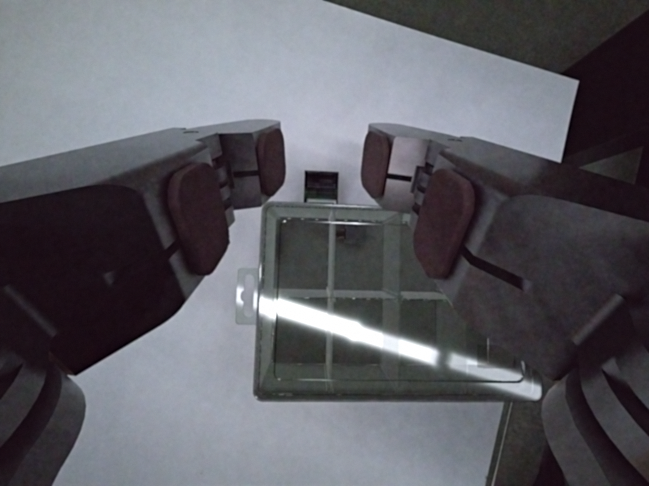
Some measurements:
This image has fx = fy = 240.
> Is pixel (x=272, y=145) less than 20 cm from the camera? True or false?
true
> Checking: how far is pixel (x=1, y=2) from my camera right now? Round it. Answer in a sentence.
Measured from the camera, pixel (x=1, y=2) is 20 cm away.
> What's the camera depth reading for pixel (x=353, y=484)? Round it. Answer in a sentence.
The distance from the camera to pixel (x=353, y=484) is 20 cm.
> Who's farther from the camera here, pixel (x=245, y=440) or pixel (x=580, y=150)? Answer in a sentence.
Out of pixel (x=245, y=440) and pixel (x=580, y=150), the one further from the camera is pixel (x=580, y=150).
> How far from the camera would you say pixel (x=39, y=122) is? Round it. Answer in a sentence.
From the viewpoint of this photo, pixel (x=39, y=122) is 20 cm away.
